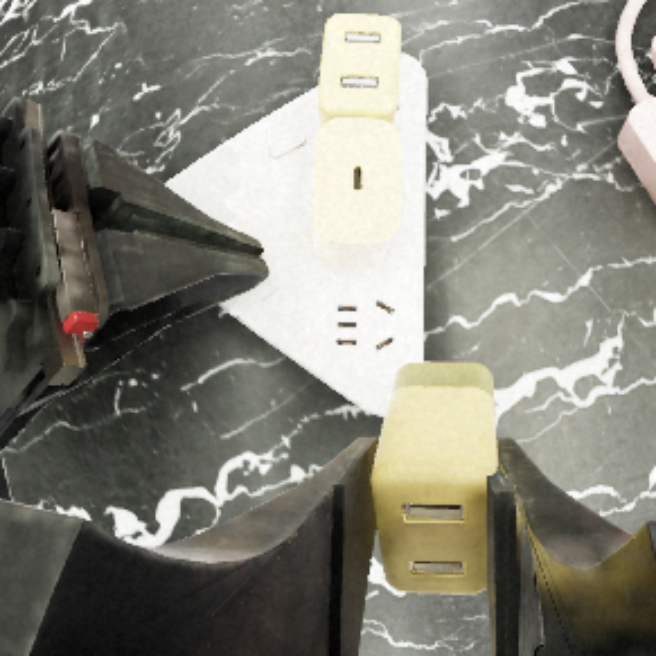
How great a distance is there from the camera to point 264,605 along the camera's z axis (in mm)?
72

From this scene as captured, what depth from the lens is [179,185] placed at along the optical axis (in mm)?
225

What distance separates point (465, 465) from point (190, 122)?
0.785ft

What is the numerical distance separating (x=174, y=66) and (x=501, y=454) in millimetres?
269

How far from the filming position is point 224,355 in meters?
0.265

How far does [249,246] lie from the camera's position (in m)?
0.199

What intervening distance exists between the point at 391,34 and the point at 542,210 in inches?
4.18

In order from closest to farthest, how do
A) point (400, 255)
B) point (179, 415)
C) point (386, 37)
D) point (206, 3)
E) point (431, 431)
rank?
1. point (431, 431)
2. point (386, 37)
3. point (400, 255)
4. point (179, 415)
5. point (206, 3)

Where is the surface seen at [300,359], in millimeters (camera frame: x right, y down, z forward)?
(-10, 12, 216)

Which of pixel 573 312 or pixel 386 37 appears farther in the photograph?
pixel 573 312

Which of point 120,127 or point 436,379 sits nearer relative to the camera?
point 436,379

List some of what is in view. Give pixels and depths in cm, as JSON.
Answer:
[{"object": "yellow plug", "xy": [436, 551], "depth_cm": 11.9}, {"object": "yellow-orange plug", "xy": [346, 167], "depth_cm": 17.9}]

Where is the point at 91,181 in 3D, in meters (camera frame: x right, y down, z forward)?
(-0.066, -0.040, 0.149)

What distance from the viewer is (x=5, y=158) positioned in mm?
141

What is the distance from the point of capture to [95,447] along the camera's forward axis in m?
0.278

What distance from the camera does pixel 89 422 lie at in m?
0.280

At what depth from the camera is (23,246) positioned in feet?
0.422

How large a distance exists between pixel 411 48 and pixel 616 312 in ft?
0.525
